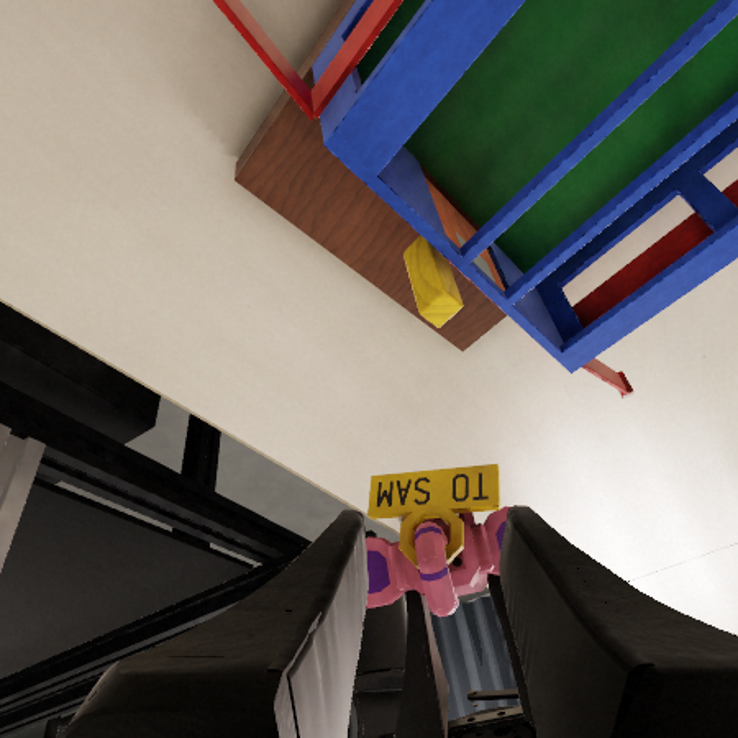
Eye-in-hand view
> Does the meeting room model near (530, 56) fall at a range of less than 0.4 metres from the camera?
yes
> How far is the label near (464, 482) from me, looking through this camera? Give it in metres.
~0.171 metres
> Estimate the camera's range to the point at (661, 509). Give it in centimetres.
~48.1 centimetres
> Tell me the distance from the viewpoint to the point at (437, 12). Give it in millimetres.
~130 millimetres
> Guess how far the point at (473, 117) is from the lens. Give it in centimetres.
~20.2 centimetres
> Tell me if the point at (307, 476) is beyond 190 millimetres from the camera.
yes
